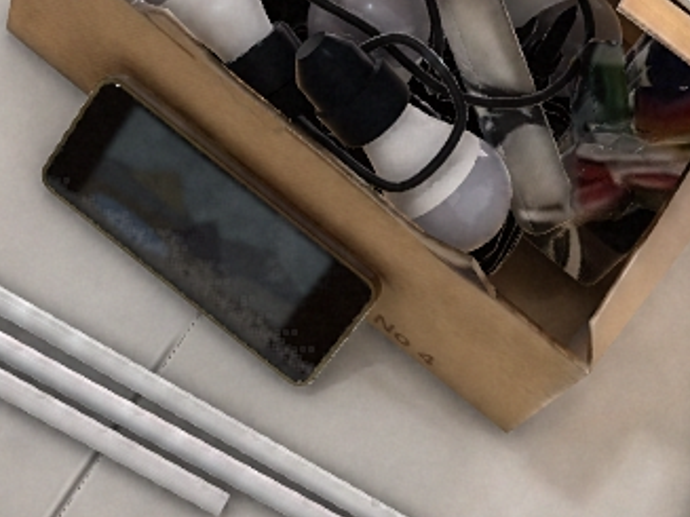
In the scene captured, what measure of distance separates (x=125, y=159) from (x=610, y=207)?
239mm

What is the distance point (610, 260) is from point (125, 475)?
264 mm

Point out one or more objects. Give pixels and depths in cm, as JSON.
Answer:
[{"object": "black smartphone", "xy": [260, 281], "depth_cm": 103.8}]

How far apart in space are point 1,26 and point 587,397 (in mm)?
357

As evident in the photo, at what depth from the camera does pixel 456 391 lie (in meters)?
1.077

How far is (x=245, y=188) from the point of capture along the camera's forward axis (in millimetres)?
1019

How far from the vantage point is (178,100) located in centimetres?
102.0

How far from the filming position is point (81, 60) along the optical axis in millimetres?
1056

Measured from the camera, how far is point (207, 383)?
105.4cm

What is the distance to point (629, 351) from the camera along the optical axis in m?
1.110

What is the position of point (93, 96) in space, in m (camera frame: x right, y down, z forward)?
(-0.121, -0.079, 1.029)

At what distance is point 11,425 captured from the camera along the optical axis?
1.026 metres

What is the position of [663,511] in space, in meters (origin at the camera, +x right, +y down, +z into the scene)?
(0.164, 0.131, 1.086)

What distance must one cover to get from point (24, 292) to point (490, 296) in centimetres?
23.9

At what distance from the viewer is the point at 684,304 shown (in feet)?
3.693
